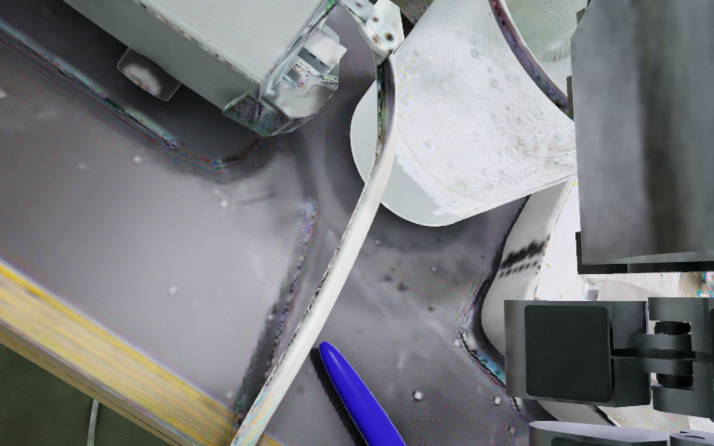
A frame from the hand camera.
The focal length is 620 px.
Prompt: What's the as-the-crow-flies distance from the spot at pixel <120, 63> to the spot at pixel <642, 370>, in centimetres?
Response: 21.3 centimeters

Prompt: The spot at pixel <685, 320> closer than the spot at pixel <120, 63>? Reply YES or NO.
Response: YES

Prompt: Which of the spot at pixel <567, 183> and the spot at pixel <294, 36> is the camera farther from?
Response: the spot at pixel <567, 183>

